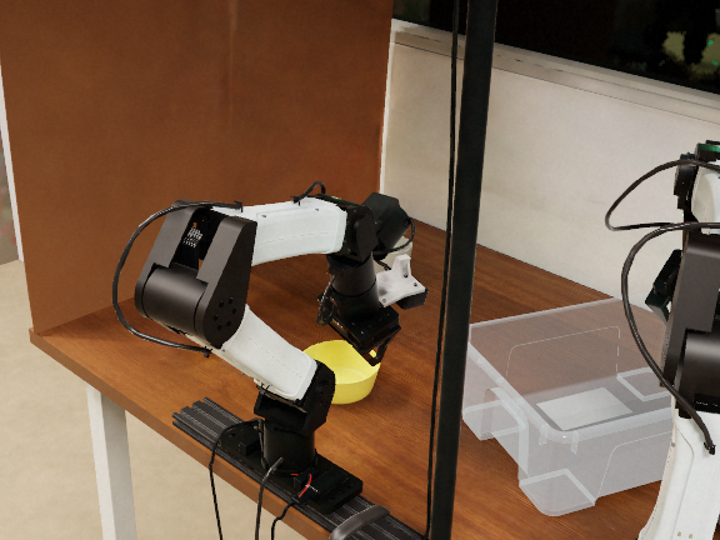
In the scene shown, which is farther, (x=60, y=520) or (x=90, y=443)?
(x=90, y=443)

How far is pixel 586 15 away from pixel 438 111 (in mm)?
358

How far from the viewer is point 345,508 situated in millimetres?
1138

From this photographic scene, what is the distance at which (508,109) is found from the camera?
1.727 meters

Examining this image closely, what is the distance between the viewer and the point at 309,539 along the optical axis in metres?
1.143

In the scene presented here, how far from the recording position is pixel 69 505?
88.54 inches

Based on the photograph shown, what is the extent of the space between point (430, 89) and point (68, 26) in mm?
736

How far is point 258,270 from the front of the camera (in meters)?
1.738

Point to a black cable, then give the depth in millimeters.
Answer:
[448,241], 849 millimeters

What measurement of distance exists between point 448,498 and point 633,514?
31.7 centimetres

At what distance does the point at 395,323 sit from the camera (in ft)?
4.007

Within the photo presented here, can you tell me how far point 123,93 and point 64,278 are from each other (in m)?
0.307

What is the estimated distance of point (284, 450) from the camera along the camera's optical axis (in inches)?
45.06

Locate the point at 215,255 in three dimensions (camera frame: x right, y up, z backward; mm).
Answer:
(-138, 14, -903)

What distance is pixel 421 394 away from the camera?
4.555ft

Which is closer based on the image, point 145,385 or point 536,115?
point 145,385

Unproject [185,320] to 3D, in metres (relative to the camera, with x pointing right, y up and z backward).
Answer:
(-0.166, -0.048, -0.903)

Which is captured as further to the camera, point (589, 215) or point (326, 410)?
point (589, 215)
